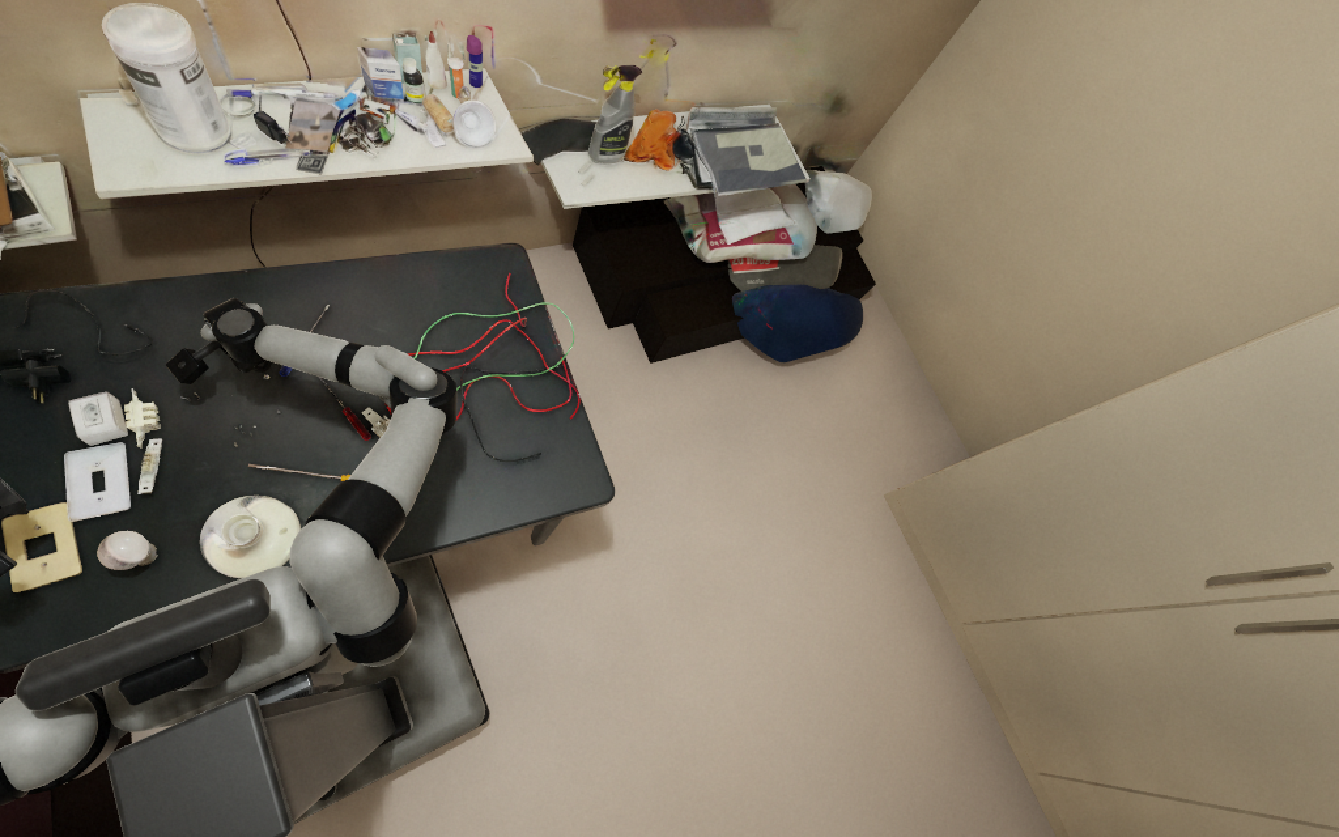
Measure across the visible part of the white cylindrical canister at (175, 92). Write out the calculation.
Physical size ≈ 12.8 cm
Edge pixels: (145, 109), (209, 74)
Size in the image = √((209 - 145)² + (109 - 74)²) = 73 px
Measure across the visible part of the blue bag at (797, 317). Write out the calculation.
Physical size ≈ 26.9 cm
Edge pixels: (796, 285), (799, 358)
Size in the image = √((799 - 796)² + (358 - 285)²) = 73 px
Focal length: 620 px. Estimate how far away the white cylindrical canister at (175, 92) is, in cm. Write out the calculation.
Depth = focal length · physical size / size in the image = 620 · 12.8 / 73 = 108.7 cm
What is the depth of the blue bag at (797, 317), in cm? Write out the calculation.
Depth = focal length · physical size / size in the image = 620 · 26.9 / 73 = 228.5 cm
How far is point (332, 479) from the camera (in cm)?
112.0
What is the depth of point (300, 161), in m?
1.25
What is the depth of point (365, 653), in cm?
74.2
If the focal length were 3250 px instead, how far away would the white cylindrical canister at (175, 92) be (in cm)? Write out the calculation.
Depth = focal length · physical size / size in the image = 3250 · 12.8 / 73 = 569.9 cm
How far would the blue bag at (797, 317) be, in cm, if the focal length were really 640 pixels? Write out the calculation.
Depth = focal length · physical size / size in the image = 640 · 26.9 / 73 = 235.8 cm
